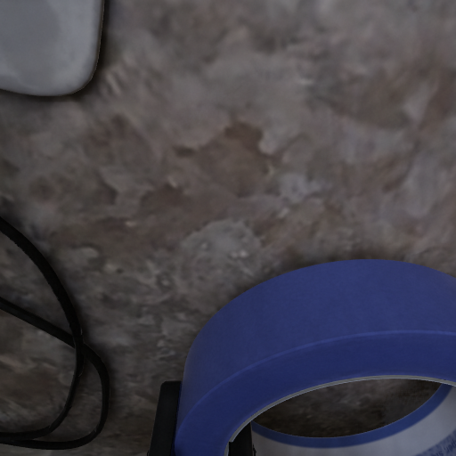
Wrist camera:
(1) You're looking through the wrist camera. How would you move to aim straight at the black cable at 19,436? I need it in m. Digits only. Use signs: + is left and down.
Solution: 0.094, 0.062
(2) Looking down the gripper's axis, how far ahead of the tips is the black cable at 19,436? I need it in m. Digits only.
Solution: 0.019
